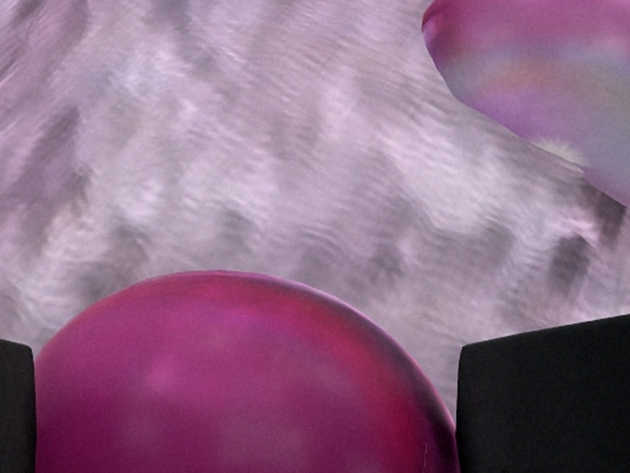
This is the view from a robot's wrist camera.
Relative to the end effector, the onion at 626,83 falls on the right.
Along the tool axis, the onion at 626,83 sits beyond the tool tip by 5 centimeters.
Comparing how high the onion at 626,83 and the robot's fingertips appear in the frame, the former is higher.
